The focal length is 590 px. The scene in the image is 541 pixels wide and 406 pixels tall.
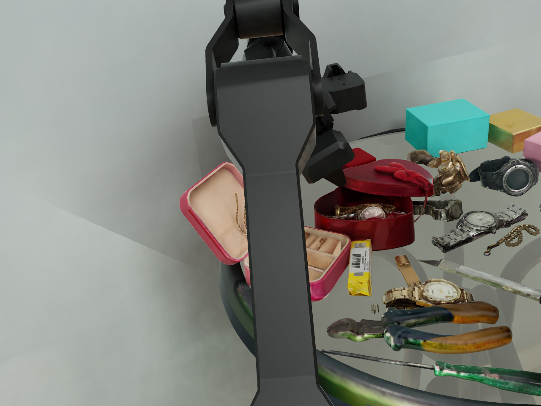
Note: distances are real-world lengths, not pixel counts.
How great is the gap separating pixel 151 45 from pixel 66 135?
0.596ft

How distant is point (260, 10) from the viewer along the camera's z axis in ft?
1.504

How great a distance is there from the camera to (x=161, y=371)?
3.635 feet

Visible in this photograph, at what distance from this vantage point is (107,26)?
83.3cm

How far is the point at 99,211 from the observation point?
0.936 metres

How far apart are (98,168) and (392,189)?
442 millimetres

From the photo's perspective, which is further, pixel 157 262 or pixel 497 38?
pixel 497 38

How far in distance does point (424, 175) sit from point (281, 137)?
467 mm

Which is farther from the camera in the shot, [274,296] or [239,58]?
[239,58]

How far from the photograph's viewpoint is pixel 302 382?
1.210 ft

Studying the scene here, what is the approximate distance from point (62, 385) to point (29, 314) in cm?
15.9

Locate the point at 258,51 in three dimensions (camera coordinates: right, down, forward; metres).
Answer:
(-0.013, -0.164, 0.643)

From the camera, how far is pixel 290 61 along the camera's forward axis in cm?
42.0

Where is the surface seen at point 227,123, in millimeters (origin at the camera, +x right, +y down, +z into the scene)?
(-30, -55, 411)

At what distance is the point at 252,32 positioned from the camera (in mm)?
470

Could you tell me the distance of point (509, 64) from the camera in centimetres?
115.1

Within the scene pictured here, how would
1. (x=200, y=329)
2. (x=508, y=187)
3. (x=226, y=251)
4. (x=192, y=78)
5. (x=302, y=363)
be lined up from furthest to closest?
1. (x=200, y=329)
2. (x=192, y=78)
3. (x=508, y=187)
4. (x=226, y=251)
5. (x=302, y=363)
